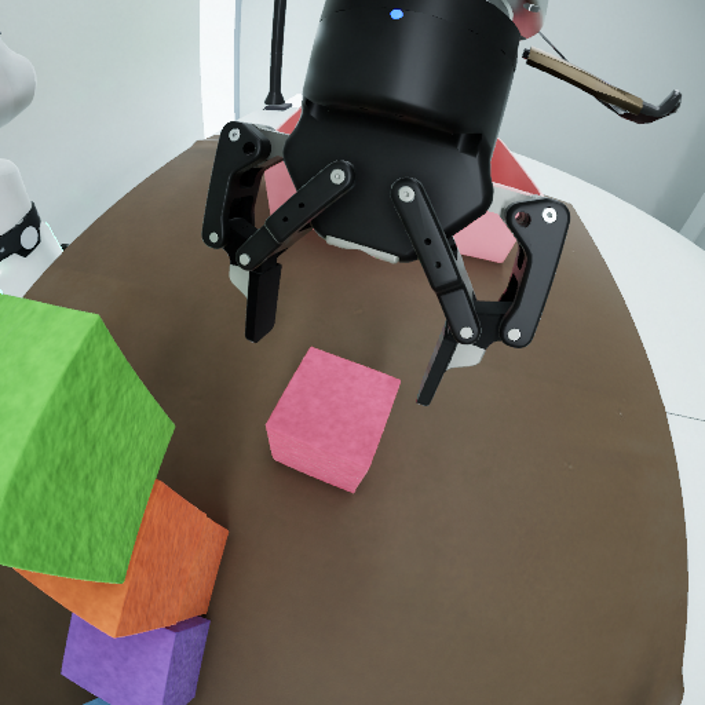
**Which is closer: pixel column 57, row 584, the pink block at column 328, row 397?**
pixel column 57, row 584

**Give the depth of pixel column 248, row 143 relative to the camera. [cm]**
11.9 cm

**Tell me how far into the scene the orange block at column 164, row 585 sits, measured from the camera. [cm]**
10.4 cm

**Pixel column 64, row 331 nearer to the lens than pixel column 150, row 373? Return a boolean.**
true

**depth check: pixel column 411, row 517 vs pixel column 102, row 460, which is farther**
pixel column 411, row 517

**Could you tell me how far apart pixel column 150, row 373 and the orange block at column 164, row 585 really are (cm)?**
20.1 cm

